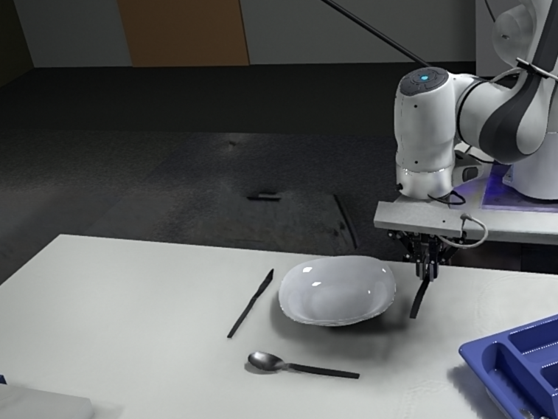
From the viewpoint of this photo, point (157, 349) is 1.30 meters away.
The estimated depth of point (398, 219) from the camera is 1.07 meters.
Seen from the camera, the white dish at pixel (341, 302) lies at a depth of 1.34 meters.
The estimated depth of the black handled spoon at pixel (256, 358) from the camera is 1.23 meters.
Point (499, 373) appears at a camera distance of 1.12 meters.
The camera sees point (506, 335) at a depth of 1.13 meters.
